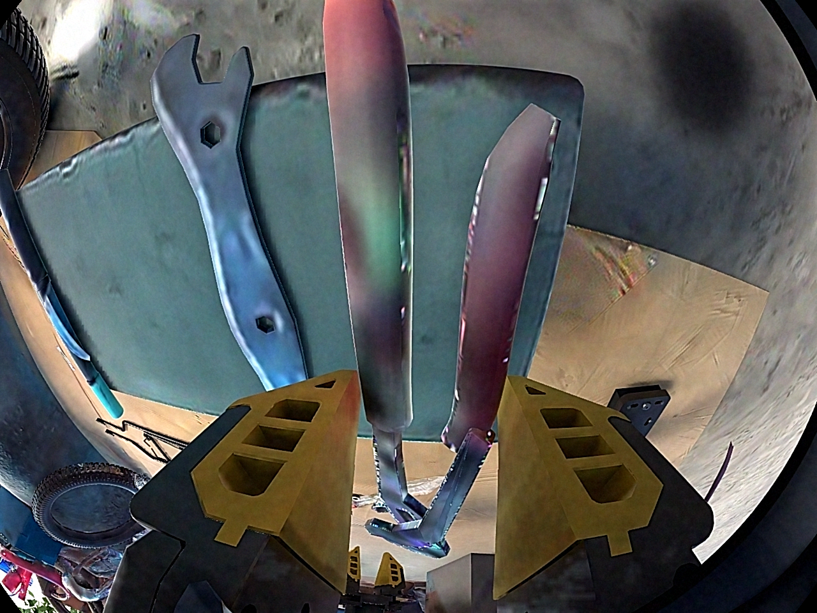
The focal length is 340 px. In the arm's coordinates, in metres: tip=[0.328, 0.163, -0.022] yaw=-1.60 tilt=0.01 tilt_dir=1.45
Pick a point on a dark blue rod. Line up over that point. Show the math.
Dark blue rod: pixel (41, 287)
Spot straight below the gripper: (433, 292)
Gap right in the picture ≈ -0.275 m
Gap up in the picture ≈ 0.006 m
Picture right, in the arm's axes = (cos(yaw), sin(yaw)) = (cos(-1.60), sin(-1.60)) = (-0.029, -1.000)
Picture up, in the arm's axes = (-sin(yaw), cos(yaw)) = (1.000, -0.029)
Move = gap right × picture right + gap up × picture up = -0.275 × (-0.029, -1.000) + 0.006 × (1.000, -0.029) = (0.014, 0.275) m
Target = tip + move = (0.328, 0.163) + (0.014, 0.275) = (0.342, 0.438) m
Length of the move = √(0.014² + 0.275²) = 0.275 m
Lined up before the move (within 0.02 m)? 0.275 ≥ 0.02, so no
